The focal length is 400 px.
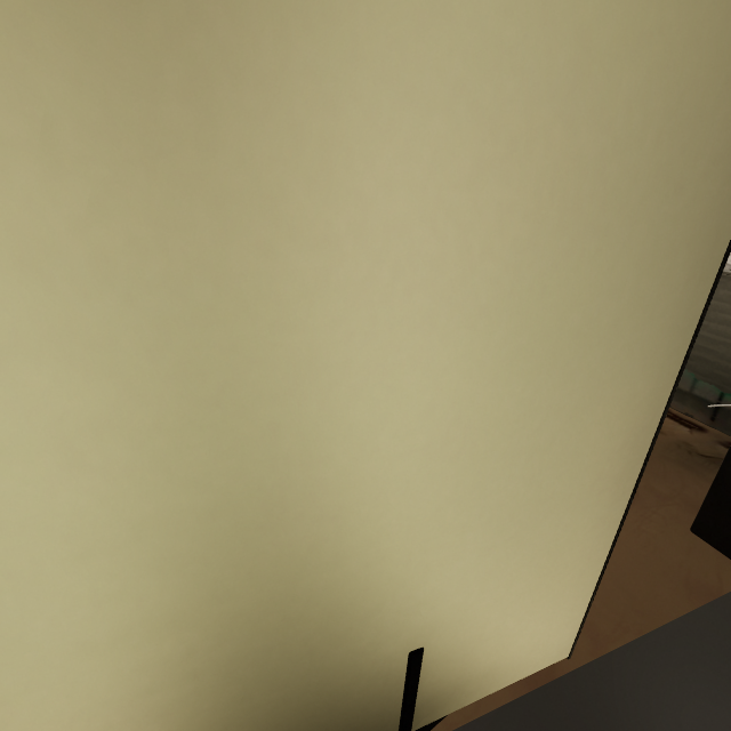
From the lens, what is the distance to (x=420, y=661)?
738mm

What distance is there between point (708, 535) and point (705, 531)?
1.3cm

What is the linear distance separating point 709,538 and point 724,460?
0.30 metres

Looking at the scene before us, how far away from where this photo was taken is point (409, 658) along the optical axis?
0.71 metres

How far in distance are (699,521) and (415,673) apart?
130.4cm

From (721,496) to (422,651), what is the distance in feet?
4.20

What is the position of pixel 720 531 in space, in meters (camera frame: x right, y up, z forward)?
(1.218, -0.571, 1.379)

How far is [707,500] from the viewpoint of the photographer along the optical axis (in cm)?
140.5

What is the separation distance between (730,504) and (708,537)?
0.525ft

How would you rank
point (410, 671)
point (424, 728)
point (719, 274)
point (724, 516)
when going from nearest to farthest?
point (719, 274), point (410, 671), point (424, 728), point (724, 516)

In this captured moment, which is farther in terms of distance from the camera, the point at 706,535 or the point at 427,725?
the point at 706,535

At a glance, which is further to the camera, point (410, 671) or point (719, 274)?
point (410, 671)

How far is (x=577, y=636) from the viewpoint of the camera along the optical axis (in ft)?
3.13

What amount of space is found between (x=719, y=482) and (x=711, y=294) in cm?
112.2

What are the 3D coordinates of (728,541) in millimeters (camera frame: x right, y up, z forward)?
(1229, -598, 1360)

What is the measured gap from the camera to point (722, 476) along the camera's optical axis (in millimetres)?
1354

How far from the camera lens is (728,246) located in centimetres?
59.3

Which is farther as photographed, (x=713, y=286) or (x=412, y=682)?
(x=412, y=682)

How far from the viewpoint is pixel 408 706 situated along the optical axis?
0.78 m

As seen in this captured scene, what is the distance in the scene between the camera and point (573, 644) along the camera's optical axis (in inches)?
38.03

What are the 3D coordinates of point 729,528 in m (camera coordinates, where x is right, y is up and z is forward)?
(1.225, -0.548, 1.353)

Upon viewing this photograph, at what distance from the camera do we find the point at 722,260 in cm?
60.1

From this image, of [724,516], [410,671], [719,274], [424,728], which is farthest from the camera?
[724,516]
